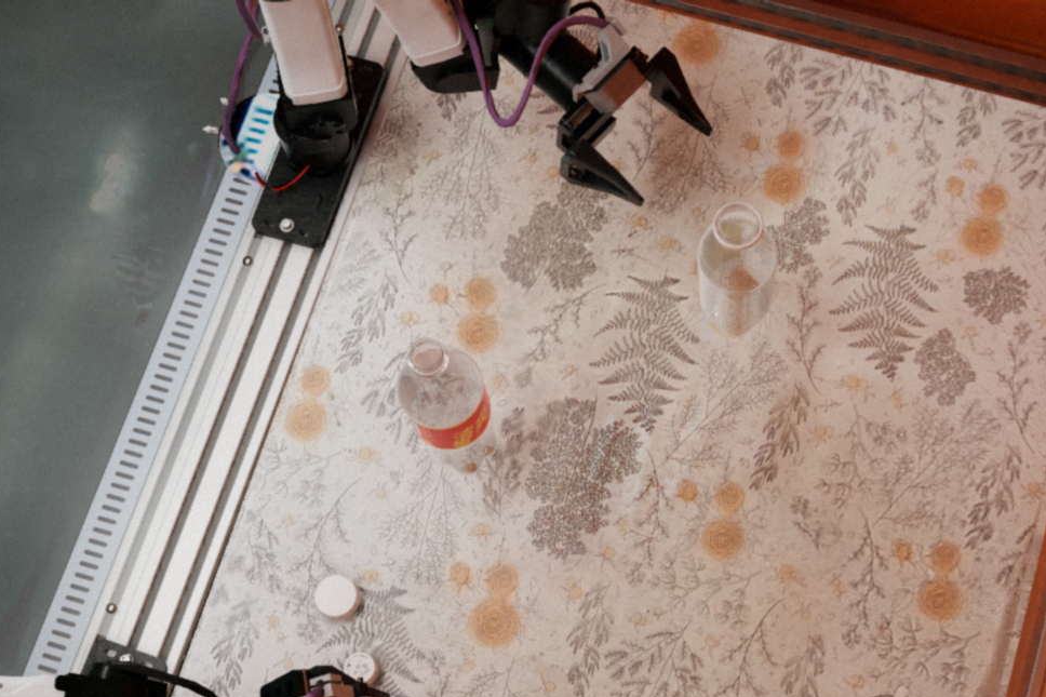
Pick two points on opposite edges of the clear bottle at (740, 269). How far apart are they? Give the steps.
Actual span ≈ 7.0 cm
Edges: (698, 269), (776, 269)
Span in pixels = 776 - 698 = 78 px
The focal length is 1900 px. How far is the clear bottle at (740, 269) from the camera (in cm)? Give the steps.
Distance = focal length · actual span / span in pixels = 1900 · 7.0 / 78 = 170.5 cm
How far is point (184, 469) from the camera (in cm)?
175.2
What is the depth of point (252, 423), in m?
1.771
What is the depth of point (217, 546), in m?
1.730
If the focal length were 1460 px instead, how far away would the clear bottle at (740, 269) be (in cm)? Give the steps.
Distance = focal length · actual span / span in pixels = 1460 · 7.0 / 78 = 131.0 cm
